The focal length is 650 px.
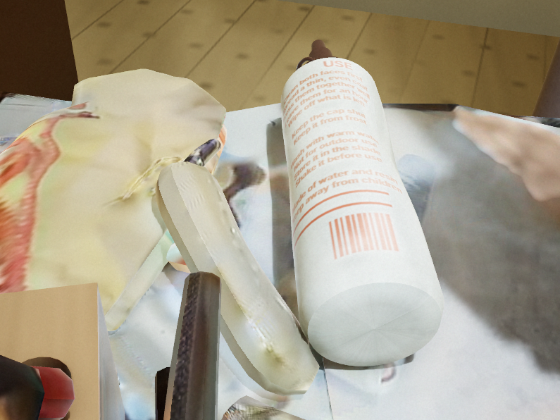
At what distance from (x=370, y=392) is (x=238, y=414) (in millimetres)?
61

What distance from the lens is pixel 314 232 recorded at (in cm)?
29.1

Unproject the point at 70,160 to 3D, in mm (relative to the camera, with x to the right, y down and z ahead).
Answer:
(-116, -28, 364)

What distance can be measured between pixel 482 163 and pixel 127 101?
23.3 centimetres

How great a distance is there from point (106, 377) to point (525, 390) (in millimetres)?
190

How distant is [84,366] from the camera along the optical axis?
0.202m

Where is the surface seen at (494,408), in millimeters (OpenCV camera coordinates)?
(96, 89, 289)

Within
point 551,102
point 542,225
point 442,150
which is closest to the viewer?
point 542,225

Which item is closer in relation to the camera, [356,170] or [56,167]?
[356,170]

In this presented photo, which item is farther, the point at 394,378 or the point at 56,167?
the point at 56,167

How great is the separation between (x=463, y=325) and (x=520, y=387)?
0.130 feet

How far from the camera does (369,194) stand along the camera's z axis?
0.295 meters

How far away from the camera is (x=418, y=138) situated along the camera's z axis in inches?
17.33

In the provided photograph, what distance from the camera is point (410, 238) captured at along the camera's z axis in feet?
0.923

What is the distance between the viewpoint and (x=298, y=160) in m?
0.339

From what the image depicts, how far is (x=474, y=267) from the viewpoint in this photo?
353 millimetres

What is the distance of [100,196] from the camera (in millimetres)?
346
